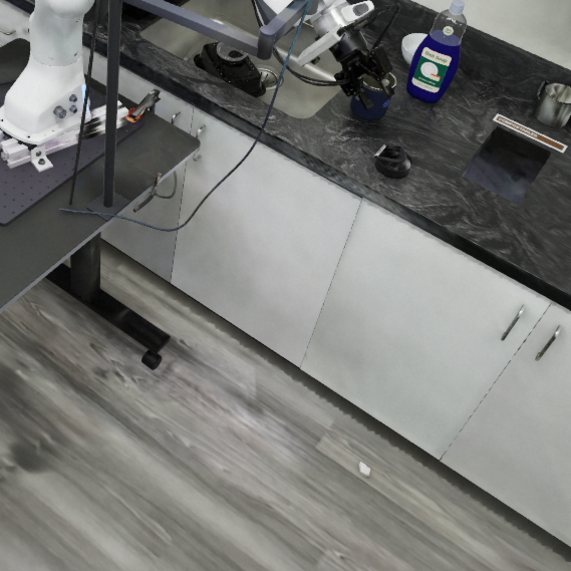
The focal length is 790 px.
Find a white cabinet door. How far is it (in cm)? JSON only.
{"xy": [251, 230], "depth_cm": 211.3}
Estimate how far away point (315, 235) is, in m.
1.973
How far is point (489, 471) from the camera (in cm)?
206.4
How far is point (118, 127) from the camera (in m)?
1.846
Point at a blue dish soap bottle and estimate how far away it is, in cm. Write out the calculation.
Position in the image: (431, 67)
Opposite edges: (417, 99), (464, 4)
Size in pixels = √((464 - 417)² + (99 - 4)²) = 106 px
Physical size ≈ 26.2 cm
Depth = focal length × physical size / size in pixels = 790 × 26.2 / 106 = 195.3 cm
